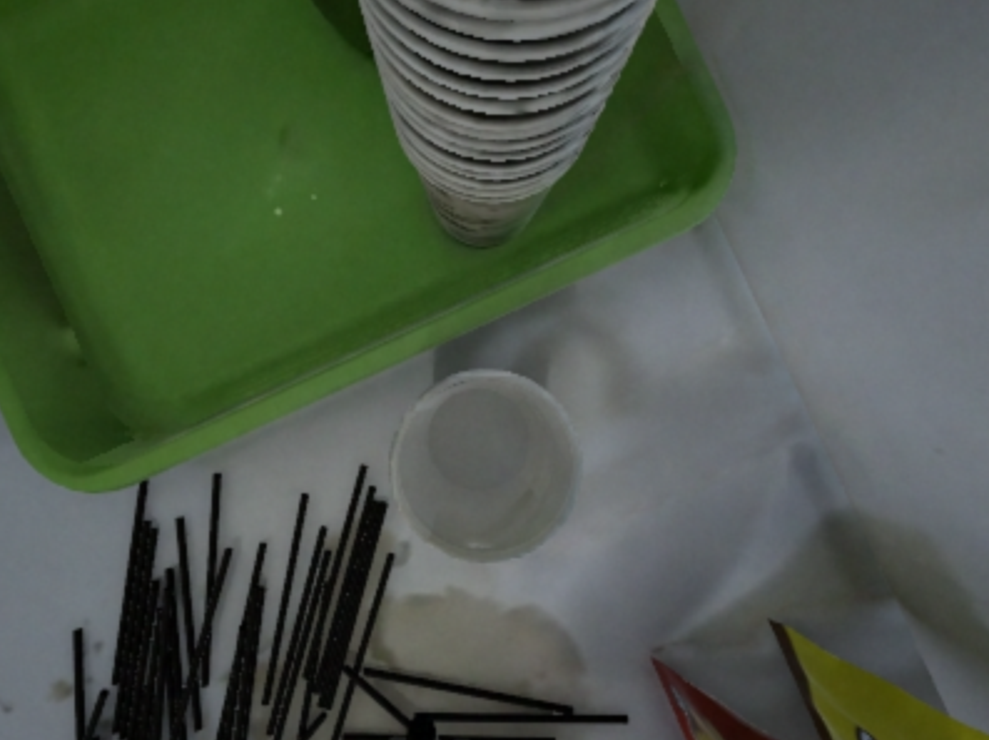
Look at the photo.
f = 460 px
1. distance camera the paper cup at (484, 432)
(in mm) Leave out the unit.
248
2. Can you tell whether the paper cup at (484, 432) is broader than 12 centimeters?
No.
